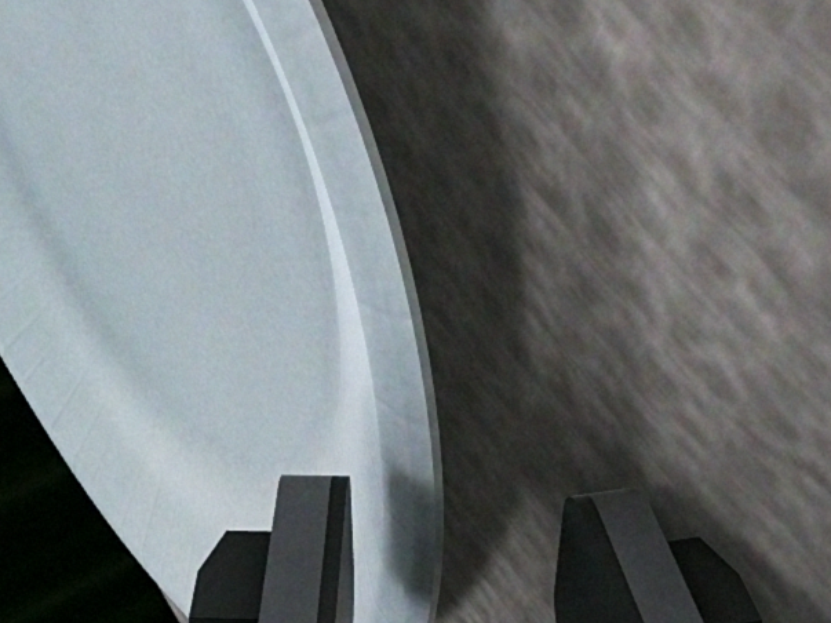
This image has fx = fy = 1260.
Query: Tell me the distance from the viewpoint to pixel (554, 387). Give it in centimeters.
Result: ~13.3 cm
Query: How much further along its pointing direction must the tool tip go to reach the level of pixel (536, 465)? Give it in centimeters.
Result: ~1.9 cm
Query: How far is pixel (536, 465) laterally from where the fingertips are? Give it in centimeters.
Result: 0.8 cm right
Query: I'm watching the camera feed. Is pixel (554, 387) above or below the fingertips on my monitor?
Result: above
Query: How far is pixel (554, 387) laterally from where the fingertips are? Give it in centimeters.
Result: 0.9 cm right
